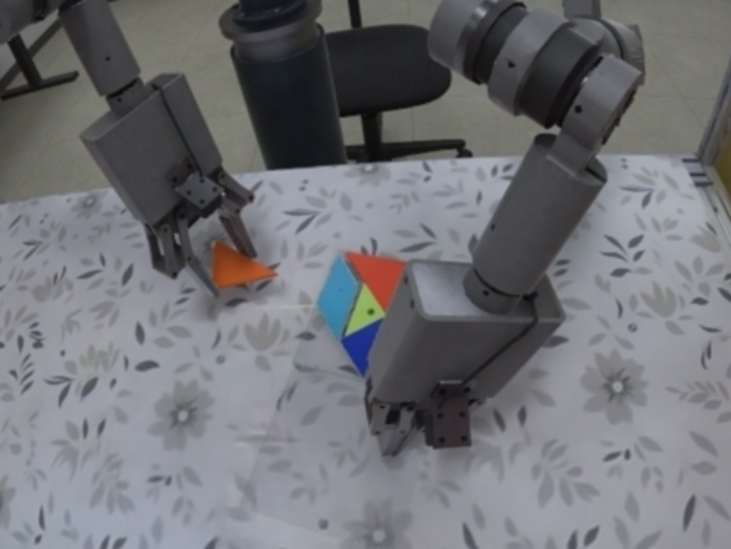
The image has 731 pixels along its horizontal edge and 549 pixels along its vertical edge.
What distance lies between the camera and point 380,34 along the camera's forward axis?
140.9 centimetres

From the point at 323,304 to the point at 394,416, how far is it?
0.595 ft

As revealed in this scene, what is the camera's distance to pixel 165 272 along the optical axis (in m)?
0.456

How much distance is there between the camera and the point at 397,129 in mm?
1886

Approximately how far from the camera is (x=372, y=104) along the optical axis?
1217 mm

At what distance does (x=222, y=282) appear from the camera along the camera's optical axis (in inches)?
20.66

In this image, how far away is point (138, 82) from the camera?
0.372 metres

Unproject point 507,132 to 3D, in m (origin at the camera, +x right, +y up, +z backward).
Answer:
(0.515, 0.518, -1.810)

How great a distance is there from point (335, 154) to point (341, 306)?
1.456 feet

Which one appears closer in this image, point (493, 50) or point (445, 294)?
point (493, 50)

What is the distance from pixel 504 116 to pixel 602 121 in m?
1.817

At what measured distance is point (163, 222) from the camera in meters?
0.436

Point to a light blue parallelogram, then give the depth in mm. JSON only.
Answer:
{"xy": [338, 308], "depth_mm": 534}

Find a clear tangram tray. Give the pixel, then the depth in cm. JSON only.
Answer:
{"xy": [372, 502], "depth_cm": 41.7}

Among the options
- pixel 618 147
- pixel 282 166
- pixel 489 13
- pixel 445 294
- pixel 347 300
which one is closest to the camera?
pixel 489 13

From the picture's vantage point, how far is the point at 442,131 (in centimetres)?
185.2

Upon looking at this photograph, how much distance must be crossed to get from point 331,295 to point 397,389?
234mm

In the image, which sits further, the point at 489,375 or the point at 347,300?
the point at 347,300

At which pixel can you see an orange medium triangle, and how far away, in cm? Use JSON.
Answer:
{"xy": [234, 262], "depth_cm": 54.0}

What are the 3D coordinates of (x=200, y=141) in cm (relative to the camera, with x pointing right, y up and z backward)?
(-14.5, 11.5, -43.2)
